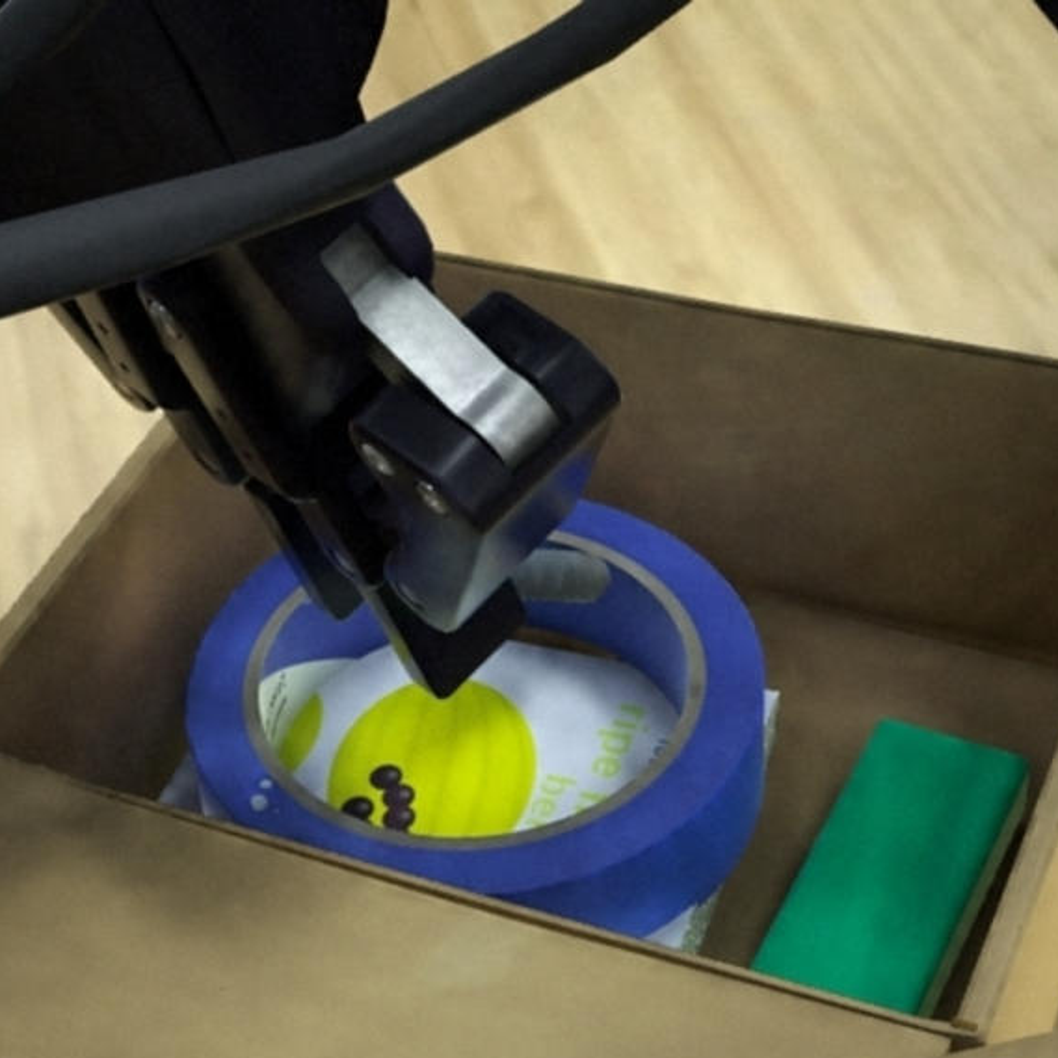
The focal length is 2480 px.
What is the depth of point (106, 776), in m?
0.446
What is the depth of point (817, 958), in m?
0.413
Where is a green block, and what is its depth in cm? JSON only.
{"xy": [936, 819], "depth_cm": 43.2}
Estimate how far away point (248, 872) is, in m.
0.364
